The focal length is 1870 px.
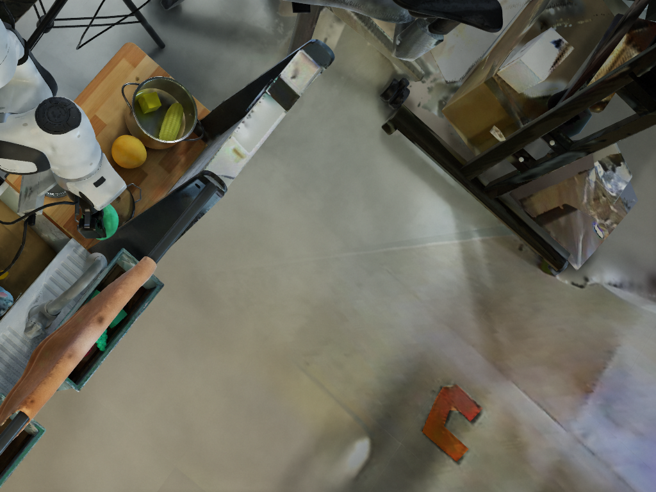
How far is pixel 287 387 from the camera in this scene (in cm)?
423.5

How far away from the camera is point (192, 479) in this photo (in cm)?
406.9

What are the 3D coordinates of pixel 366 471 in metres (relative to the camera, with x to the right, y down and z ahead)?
(0.088, 0.515, 4.266)

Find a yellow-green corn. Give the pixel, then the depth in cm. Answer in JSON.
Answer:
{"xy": [176, 115], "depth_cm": 359.8}

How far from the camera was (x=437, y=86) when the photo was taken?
465.5cm

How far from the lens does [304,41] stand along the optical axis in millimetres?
4359

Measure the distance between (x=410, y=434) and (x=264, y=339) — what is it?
0.417 meters

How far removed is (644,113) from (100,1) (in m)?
1.262

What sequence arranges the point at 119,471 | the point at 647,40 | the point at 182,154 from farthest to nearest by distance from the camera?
the point at 647,40 → the point at 119,471 → the point at 182,154

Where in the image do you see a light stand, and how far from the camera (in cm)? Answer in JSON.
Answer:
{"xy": [46, 27], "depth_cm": 407.4}

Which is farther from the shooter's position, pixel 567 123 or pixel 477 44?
pixel 477 44

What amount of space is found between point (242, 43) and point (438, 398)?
0.958 meters

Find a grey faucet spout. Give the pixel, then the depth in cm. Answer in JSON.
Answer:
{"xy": [95, 264], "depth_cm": 323.9}

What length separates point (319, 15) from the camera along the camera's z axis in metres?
4.555

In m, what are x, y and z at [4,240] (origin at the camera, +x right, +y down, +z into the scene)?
(-0.606, -0.010, 3.508)

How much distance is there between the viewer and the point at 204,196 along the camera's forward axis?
3040 millimetres

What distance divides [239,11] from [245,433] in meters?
1.020

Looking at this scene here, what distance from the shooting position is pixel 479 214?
4.604 metres

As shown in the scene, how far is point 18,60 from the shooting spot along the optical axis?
291.6 centimetres

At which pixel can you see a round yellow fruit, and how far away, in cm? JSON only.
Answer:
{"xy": [127, 145], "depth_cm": 350.6}

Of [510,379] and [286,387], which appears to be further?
[510,379]
